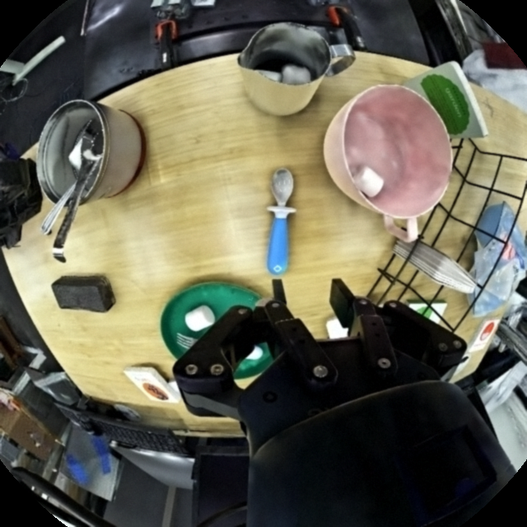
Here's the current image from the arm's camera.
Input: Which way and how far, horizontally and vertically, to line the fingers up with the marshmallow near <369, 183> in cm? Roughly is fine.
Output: 8 centimeters right, 9 centimeters up
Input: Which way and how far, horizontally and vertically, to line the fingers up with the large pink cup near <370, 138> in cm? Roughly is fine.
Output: 9 centimeters right, 14 centimeters up
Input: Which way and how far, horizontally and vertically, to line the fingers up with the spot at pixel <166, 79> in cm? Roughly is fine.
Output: 15 centimeters left, 22 centimeters up
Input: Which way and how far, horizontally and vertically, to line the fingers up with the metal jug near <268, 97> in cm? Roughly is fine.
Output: 3 centimeters left, 17 centimeters up
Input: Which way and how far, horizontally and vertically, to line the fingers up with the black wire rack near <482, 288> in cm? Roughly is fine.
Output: 24 centimeters right, 2 centimeters down
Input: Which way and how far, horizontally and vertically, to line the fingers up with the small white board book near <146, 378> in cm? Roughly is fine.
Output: 25 centimeters left, 24 centimeters down
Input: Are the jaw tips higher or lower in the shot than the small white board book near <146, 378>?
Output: higher
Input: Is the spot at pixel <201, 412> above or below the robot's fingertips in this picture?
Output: below
